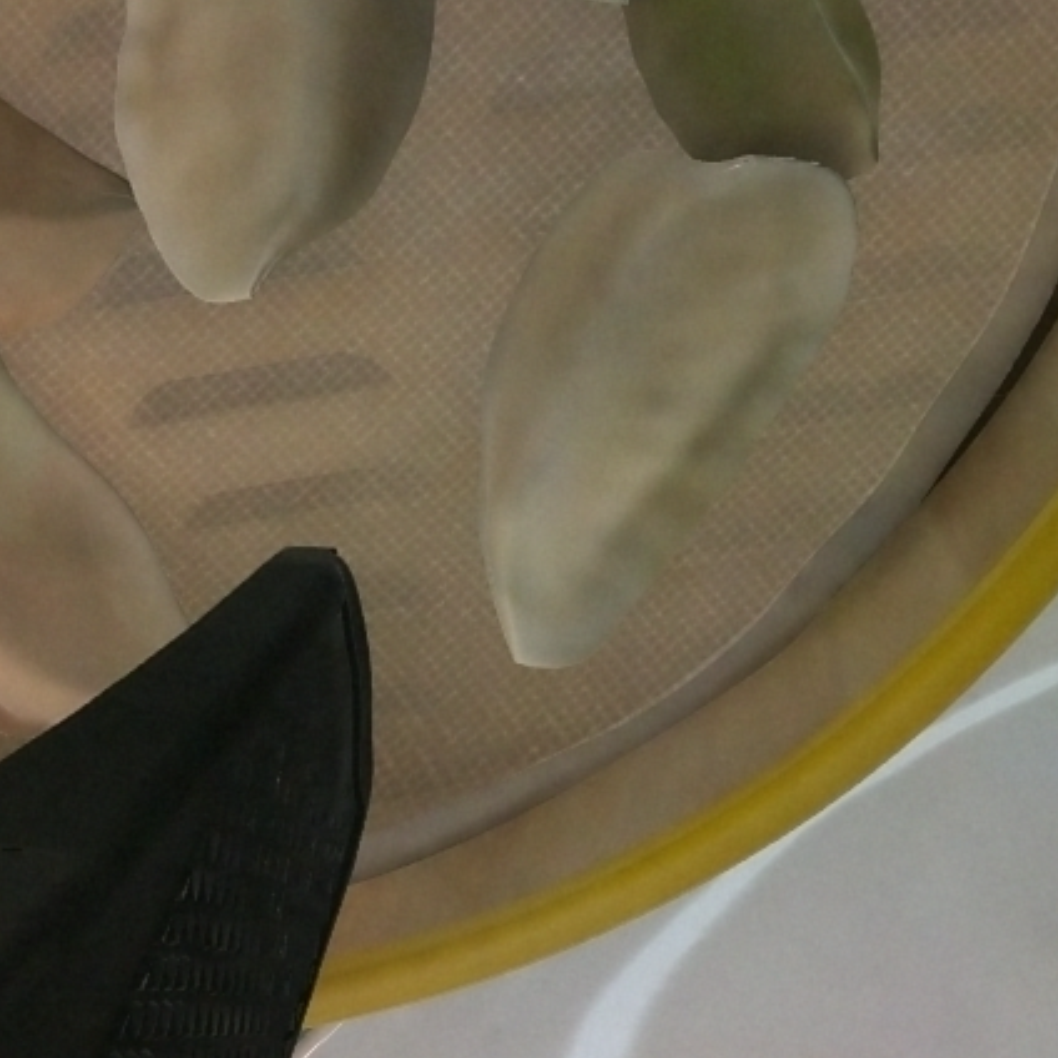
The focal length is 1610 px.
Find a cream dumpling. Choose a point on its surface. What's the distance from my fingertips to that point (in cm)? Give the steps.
Where the fingertips would meet: at (736, 662), depth ≈ 12.0 cm
Cream dumpling: at (709, 280), depth ≈ 15.7 cm
Forward = object depth - fingertip depth = 15.7 - 12.0 = 3.7 cm
Right of the fingertips ≈ -0.2 cm
Down from the fingertips ≈ -3.2 cm
Straight-line distance = √(forward² + right² + down²) = √(3.7² + (-0.2)² + (-3.2)²) = 4.9 cm
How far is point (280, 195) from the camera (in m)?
0.160
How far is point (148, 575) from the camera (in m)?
0.184
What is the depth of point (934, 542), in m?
0.174
